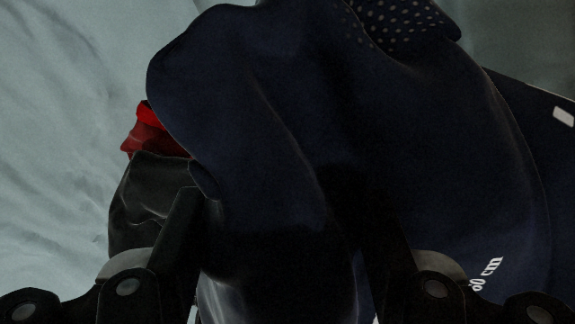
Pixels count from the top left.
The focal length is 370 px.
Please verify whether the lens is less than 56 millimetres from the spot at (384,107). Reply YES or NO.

NO

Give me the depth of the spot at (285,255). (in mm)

Roughly 93 millimetres.

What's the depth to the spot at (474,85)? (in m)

Approximately 0.119 metres.

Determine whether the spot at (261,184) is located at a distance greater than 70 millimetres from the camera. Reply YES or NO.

YES

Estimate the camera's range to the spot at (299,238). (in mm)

Roughly 92 millimetres from the viewpoint.

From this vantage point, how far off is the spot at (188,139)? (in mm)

Estimated at 85 millimetres.

